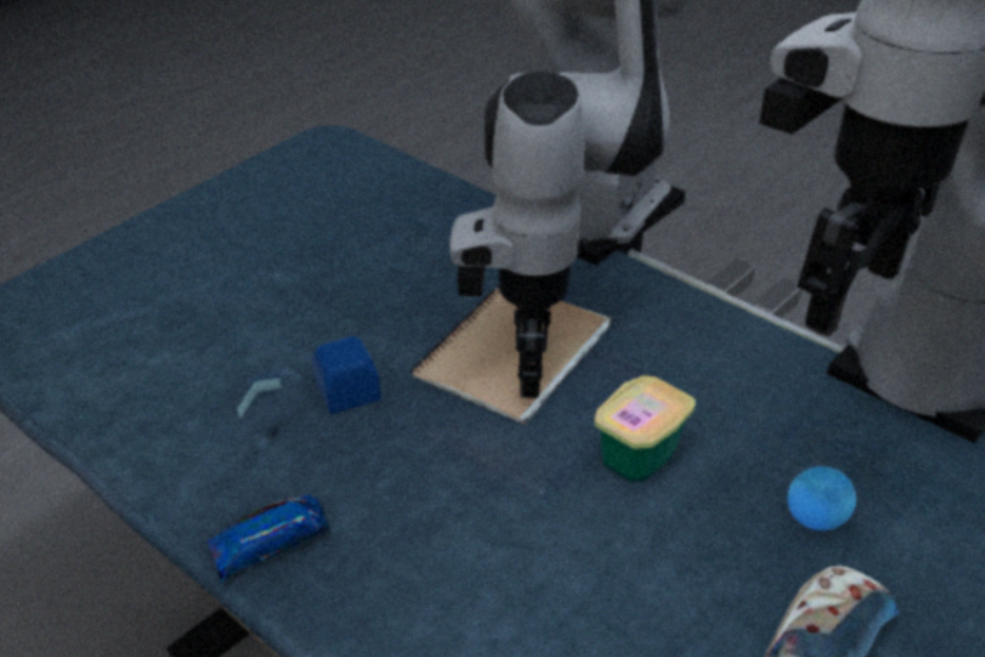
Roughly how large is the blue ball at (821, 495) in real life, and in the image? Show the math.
Physical span ≈ 6.0 cm
Edge pixels: (821, 467), (821, 529)
Span in pixels = 529 - 467 = 62 px
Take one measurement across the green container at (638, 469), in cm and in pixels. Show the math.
Physical span ≈ 7.6 cm
Edge pixels: (603, 457), (674, 451)
Span in pixels = √((674 - 603)² + (457 - 451)²) = 71 px
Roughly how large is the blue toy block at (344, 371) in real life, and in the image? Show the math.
Physical span ≈ 8.0 cm
Edge pixels: (335, 339), (355, 407)
Span in pixels = √((355 - 335)² + (407 - 339)²) = 71 px
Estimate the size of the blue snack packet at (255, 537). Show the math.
Physical span ≈ 12.1 cm
Edge pixels: (212, 557), (322, 507)
Span in pixels = √((322 - 212)² + (557 - 507)²) = 121 px
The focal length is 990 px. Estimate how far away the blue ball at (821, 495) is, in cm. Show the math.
Distance from the camera = focal length · physical span / span in pixels = 990 · 6.0 / 62 = 95.8 cm
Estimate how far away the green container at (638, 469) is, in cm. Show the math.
Distance from the camera = focal length · physical span / span in pixels = 990 · 7.6 / 71 = 106.0 cm
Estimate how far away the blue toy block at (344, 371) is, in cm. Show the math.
Distance from the camera = focal length · physical span / span in pixels = 990 · 8.0 / 71 = 111.5 cm
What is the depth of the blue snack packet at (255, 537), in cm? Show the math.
Distance from the camera = focal length · physical span / span in pixels = 990 · 12.1 / 121 = 99.0 cm
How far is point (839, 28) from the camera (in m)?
0.64
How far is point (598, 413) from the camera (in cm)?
100.6
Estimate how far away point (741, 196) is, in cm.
275.9
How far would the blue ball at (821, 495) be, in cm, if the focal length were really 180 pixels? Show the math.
Distance from the camera = focal length · physical span / span in pixels = 180 · 6.0 / 62 = 17.4 cm
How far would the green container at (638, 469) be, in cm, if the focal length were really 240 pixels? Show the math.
Distance from the camera = focal length · physical span / span in pixels = 240 · 7.6 / 71 = 25.7 cm
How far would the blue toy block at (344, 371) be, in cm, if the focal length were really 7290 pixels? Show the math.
Distance from the camera = focal length · physical span / span in pixels = 7290 · 8.0 / 71 = 821.4 cm
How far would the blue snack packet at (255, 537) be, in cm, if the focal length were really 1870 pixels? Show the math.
Distance from the camera = focal length · physical span / span in pixels = 1870 · 12.1 / 121 = 187.0 cm
